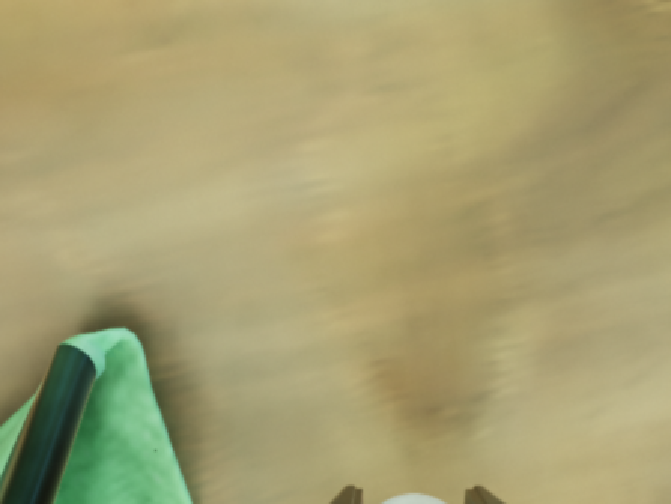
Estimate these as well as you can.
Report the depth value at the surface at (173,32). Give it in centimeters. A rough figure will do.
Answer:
13
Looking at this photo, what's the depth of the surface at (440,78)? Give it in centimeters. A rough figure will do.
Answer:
13
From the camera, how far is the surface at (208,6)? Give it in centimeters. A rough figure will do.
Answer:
13
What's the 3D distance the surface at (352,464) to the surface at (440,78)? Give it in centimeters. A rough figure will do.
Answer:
8
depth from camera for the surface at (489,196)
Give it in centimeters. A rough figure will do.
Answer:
13
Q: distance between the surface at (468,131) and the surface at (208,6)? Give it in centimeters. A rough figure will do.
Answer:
5
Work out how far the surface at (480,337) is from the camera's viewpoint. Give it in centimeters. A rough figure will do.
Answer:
14
